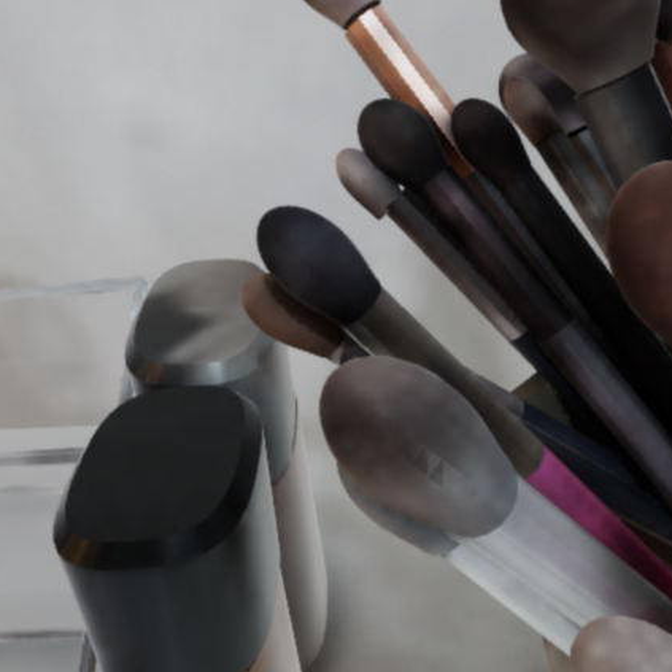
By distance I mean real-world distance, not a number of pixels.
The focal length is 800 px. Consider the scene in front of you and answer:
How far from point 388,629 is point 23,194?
9.65 inches

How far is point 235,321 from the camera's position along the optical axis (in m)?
0.126

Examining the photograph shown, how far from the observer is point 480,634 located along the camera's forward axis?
0.572ft

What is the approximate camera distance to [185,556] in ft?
0.299

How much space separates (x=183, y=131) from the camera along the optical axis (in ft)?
1.023

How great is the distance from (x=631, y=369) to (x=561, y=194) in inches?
8.76

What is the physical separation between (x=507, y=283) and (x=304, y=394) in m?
0.286

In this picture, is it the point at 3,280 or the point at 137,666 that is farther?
the point at 3,280

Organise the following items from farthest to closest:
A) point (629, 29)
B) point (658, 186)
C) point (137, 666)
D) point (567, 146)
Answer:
1. point (567, 146)
2. point (137, 666)
3. point (629, 29)
4. point (658, 186)

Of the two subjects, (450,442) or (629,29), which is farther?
(629,29)

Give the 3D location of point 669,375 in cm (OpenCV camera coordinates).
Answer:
(4.5, 0.5, 11.6)

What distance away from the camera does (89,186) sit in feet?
1.076

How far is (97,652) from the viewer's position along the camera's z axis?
0.345ft

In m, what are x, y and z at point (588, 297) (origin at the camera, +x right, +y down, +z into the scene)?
(0.035, -0.006, 0.116)

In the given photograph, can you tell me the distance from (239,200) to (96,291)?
0.166 metres

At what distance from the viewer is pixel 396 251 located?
0.345m

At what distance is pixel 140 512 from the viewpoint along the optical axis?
95 mm

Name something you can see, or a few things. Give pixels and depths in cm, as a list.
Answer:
- makeup brush (523, 288): 11.5 cm
